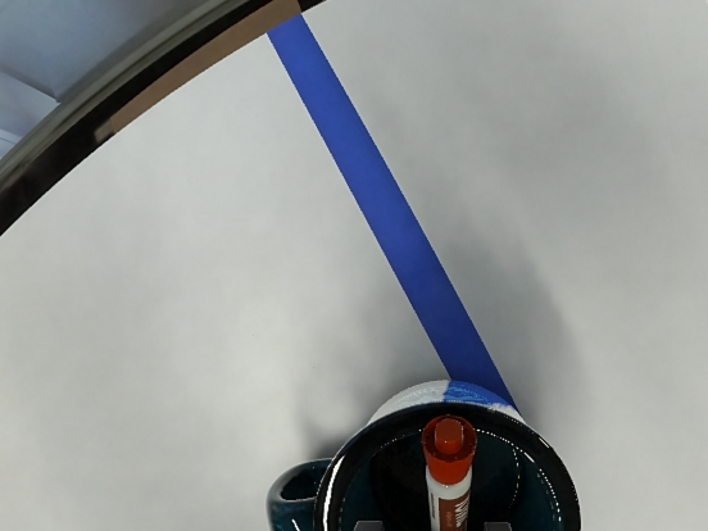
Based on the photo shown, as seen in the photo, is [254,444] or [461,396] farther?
[254,444]

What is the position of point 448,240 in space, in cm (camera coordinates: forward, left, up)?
(27.4, -4.9, 1.3)

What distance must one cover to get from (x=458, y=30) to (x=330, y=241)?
0.143 metres

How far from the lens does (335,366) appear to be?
27.9 cm

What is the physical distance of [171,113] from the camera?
310 mm

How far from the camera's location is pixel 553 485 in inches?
6.63

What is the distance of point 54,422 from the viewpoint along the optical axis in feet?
1.018

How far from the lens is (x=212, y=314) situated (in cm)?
29.4

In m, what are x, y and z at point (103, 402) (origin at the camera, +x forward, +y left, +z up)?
(0.304, 0.162, -0.080)

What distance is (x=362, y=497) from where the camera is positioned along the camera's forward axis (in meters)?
0.231

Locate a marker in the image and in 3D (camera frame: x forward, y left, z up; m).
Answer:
[441, 514], at (0.194, -0.034, -0.101)

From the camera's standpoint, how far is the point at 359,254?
0.923 feet

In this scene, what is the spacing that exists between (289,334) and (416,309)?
0.070m

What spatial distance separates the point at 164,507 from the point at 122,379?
8.3 cm

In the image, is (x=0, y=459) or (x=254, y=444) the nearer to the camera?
(x=254, y=444)

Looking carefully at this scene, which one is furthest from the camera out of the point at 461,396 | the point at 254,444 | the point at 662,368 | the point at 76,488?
the point at 76,488

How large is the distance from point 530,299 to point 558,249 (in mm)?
31

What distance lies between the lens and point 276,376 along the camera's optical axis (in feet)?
0.932
